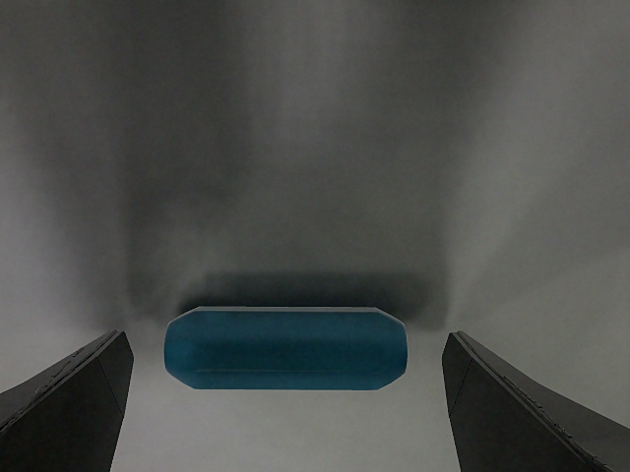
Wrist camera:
- Okay, the spot at pixel [123, 395] versus the spot at pixel [14, 436]: which one's closer to the camera?
- The spot at pixel [14, 436].
- Which one is less deep in the scene, the blue stick at pixel [332, 347] or the spot at pixel [189, 30]?
- The spot at pixel [189, 30].
- What's the depth of the spot at pixel [531, 238] in this frame (mm)?
- 134 millimetres.
- what depth is the spot at pixel [330, 141] at
Measure in mm.
- 115 millimetres.
